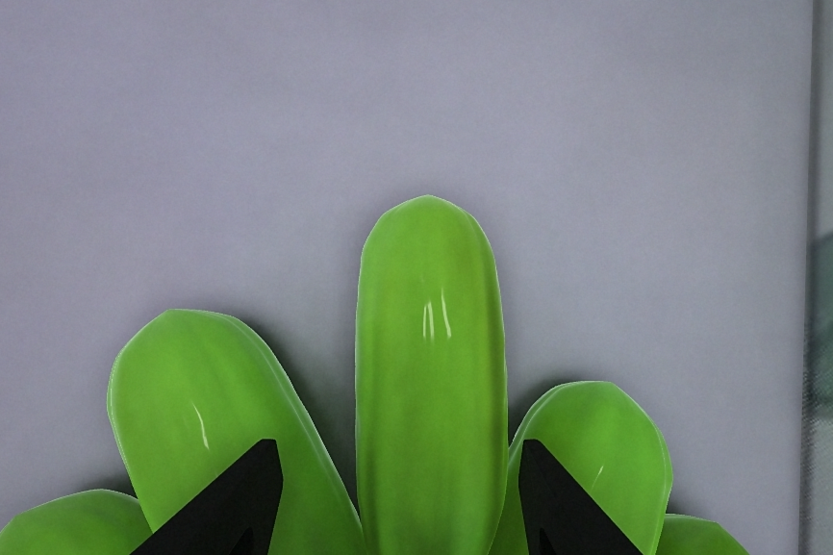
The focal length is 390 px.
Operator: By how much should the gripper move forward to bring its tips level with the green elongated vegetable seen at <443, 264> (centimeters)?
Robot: Close to 3.9 cm.
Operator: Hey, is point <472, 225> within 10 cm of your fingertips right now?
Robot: yes
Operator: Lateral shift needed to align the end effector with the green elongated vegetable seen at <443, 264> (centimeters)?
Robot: 1.1 cm right, approximately.
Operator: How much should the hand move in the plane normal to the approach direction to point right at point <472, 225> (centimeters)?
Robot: It's 2.1 cm right and 3.5 cm up in the gripper's frame.
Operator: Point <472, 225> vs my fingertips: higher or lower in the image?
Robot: In the image, point <472, 225> appears higher than the fingertips.
